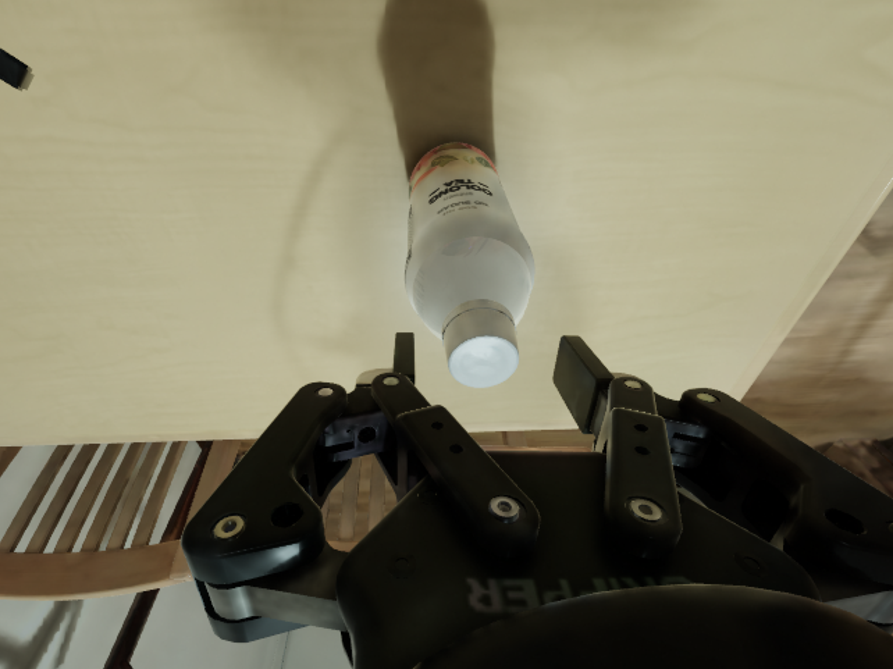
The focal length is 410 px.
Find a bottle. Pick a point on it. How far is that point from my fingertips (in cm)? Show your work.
Where the fingertips would meet: pixel (484, 351), depth ≈ 17.0 cm
Bottle: pixel (455, 260), depth ≈ 18.3 cm
Ahead = object depth - fingertip depth = 18.3 - 17.0 = 1.3 cm
Right of the fingertips ≈ -1.0 cm
Down from the fingertips ≈ -4.1 cm
Total distance = sqrt(ahead^2 + right^2 + down^2) = sqrt(1.3^2 + (-1.0)^2 + (-4.1)^2) = 4.4 cm
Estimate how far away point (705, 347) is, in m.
0.432
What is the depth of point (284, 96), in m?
0.280
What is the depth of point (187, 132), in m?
0.295
